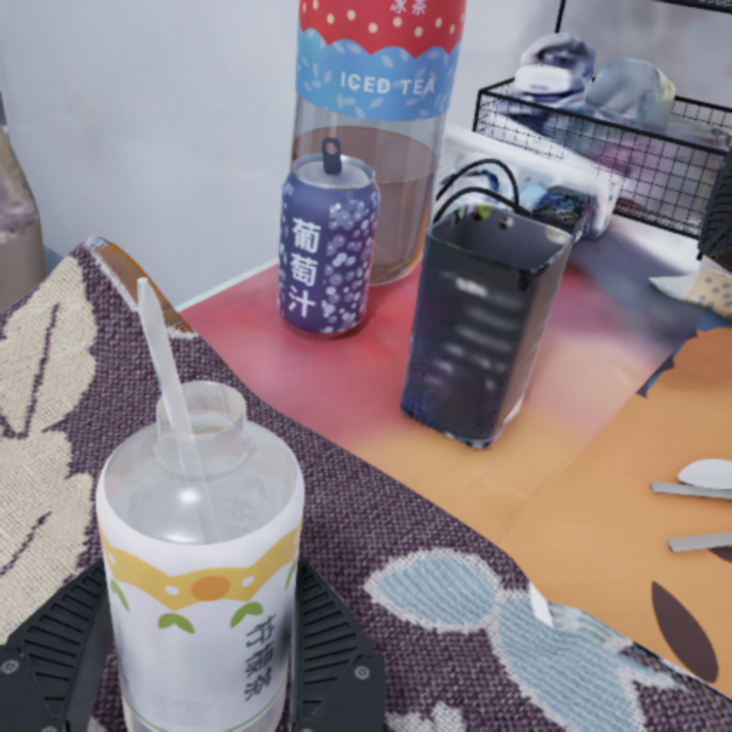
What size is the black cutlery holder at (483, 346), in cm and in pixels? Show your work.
Physical span: about 13.6 cm
Opposite edges: (436, 430), (507, 211)
Span in pixels = sqrt((507 - 436)^2 + (430 - 211)^2) = 230 px
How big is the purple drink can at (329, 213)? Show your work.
Physical span: about 13.2 cm
Opposite edges: (322, 337), (334, 137)
Span in pixels = sqrt((334 - 322)^2 + (337 - 137)^2) = 200 px
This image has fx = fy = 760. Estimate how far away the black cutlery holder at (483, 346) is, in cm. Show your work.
Depth = focal length * physical span / span in pixels = 760 * 13.6 / 230 = 44.9 cm
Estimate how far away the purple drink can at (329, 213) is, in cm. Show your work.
Depth = focal length * physical span / span in pixels = 760 * 13.2 / 200 = 50.2 cm
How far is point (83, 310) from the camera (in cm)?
45.8
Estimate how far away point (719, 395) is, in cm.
52.8
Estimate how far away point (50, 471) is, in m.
0.397
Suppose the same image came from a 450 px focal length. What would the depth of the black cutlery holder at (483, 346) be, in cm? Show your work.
Depth = focal length * physical span / span in pixels = 450 * 13.6 / 230 = 26.6 cm
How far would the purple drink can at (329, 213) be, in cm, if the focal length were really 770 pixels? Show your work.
Depth = focal length * physical span / span in pixels = 770 * 13.2 / 200 = 50.8 cm
